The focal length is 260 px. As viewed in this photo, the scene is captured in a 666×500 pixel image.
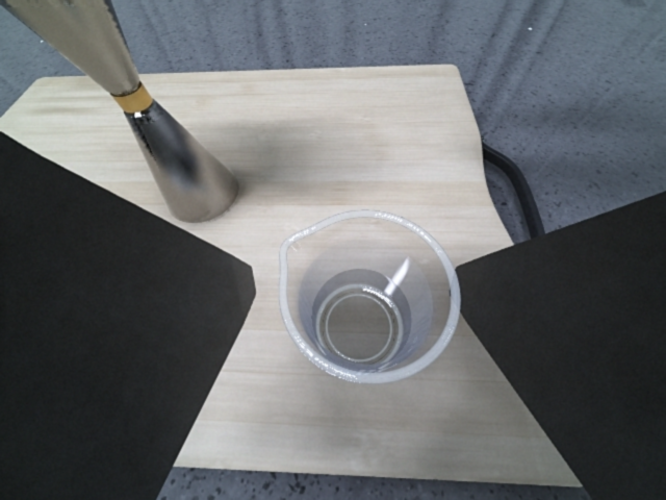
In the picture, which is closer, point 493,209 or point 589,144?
point 493,209

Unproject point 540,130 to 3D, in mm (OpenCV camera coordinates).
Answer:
(164, -94, 206)

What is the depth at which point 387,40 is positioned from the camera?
0.280m

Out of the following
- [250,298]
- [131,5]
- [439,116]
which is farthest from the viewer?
[131,5]

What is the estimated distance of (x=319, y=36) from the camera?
290mm

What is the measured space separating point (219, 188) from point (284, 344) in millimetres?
95

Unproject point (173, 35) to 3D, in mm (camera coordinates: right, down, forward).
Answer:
(-187, -251, 306)

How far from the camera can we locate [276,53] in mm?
278

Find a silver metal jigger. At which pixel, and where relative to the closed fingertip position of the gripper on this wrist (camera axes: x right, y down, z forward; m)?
[159,136], offset (-0.086, -0.061, 0.030)

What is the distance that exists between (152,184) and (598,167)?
31.1cm

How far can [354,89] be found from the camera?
0.211 meters

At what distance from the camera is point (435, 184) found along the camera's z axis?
16.2cm

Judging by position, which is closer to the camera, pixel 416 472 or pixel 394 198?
pixel 416 472

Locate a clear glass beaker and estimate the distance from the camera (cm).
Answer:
(360, 290), 10.8 cm

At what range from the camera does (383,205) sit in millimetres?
156

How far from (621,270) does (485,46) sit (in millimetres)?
330

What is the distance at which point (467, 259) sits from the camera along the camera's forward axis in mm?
138

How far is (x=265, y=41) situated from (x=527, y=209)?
313mm

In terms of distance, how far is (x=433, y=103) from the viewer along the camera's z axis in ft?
0.649
